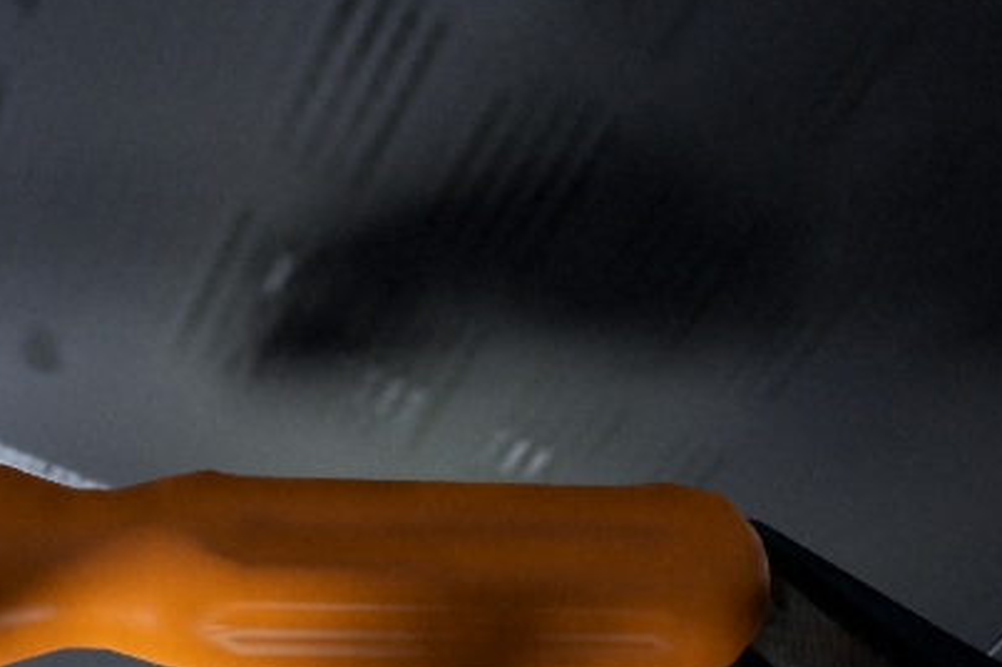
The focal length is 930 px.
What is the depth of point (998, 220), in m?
0.12
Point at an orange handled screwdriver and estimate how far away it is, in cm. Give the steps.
Pixel: (488, 576)
Opposite edges: (174, 666), (176, 475)
Size in pixels = √((176 - 174)² + (666 - 475)²) = 191 px
Actual size ≈ 1.8 cm
Distance = focal length × actual size / size in pixels = 930 × 1.8 / 191 = 8.8 cm
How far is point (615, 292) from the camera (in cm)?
12.2
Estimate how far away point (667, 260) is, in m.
0.12
